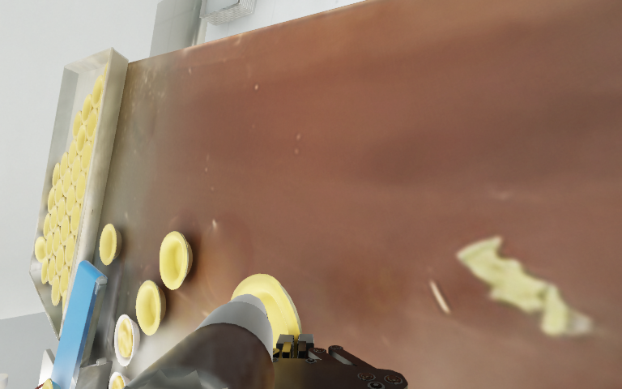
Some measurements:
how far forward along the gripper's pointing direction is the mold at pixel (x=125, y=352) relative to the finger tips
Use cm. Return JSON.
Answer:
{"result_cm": 29.3}
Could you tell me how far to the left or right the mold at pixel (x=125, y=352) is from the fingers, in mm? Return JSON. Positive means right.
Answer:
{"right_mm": -276}
